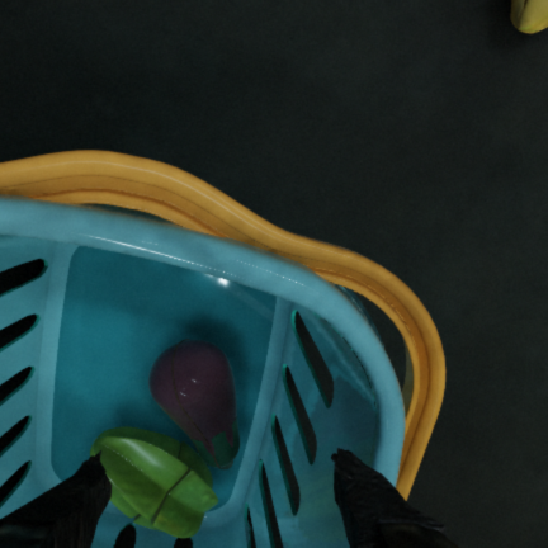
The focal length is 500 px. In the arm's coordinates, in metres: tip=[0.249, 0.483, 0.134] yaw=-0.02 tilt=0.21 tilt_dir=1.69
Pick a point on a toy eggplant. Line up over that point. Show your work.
Toy eggplant: at (199, 376)
Where the gripper would land: (246, 280)
Error right in the image ≈ -0.020 m
Error up in the image ≈ -0.035 m
Image right, in the arm's axes = (cos(yaw), sin(yaw)) = (cos(-0.02), sin(-0.02)) = (1.000, -0.020)
Image up, in the arm's axes = (-sin(yaw), cos(yaw)) = (0.020, 1.000)
Move = error right × image right + error up × image up = -0.020 × (1.000, -0.020) + (-0.035) × (0.020, 1.000) = (-0.021, -0.035) m
New position = tip + move = (0.249, 0.483) + (-0.021, -0.035) = (0.228, 0.448) m
Length of the move = √((-0.021)² + (-0.035)²) = 0.041 m
Lined up before moving (within 0.02 m)? 0.041 ≥ 0.02, so no
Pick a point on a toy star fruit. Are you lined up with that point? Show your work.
Toy star fruit: at (127, 466)
Where the gripper would land: (246, 280)
Error right in the image ≈ -0.061 m
Error up in the image ≈ -0.090 m
Image right, in the arm's axes = (cos(yaw), sin(yaw)) = (cos(-0.02), sin(-0.02)) = (1.000, -0.020)
Image up, in the arm's axes = (-sin(yaw), cos(yaw)) = (0.020, 1.000)
Move = error right × image right + error up × image up = -0.061 × (1.000, -0.020) + (-0.090) × (0.020, 1.000) = (-0.063, -0.089) m
New position = tip + move = (0.249, 0.483) + (-0.063, -0.089) = (0.186, 0.394) m
Length of the move = √((-0.063)² + (-0.089)²) = 0.109 m
Lined up (within 0.02 m)? 0.109 ≥ 0.02, so no
